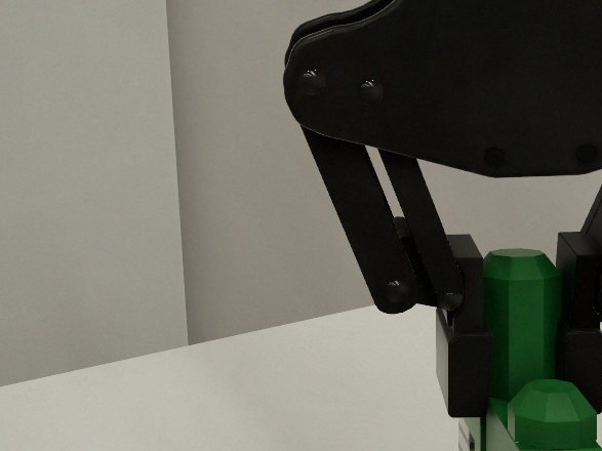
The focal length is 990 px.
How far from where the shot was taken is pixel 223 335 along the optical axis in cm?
176.2

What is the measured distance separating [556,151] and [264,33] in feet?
4.135

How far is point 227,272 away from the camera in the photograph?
1693 mm

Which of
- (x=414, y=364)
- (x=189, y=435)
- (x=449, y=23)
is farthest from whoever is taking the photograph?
(x=414, y=364)

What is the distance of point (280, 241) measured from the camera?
146.5cm

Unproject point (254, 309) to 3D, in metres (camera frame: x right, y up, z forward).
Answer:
(-0.075, -0.135, 1.602)

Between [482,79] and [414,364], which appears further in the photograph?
[414,364]

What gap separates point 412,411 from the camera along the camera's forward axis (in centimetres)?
60.7

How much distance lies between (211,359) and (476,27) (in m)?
0.545

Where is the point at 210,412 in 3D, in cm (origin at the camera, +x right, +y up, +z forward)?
(-5.6, -11.6, 61.3)

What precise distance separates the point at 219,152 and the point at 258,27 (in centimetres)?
28.5

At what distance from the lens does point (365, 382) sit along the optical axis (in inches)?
25.45

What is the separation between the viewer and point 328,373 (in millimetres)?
661

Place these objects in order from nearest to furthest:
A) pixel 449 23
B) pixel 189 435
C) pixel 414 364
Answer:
pixel 449 23
pixel 189 435
pixel 414 364

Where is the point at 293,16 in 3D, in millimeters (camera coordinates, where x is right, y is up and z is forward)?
(-10, 278, 1308)

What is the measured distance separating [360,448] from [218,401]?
0.351 ft

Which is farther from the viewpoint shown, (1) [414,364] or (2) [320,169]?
(1) [414,364]

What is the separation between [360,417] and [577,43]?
0.458 meters

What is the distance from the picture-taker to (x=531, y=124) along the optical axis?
172mm

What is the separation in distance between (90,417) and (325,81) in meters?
0.484

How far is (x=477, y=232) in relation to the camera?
1.005 metres

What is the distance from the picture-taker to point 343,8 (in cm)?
118.4

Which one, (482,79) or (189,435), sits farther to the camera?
(189,435)
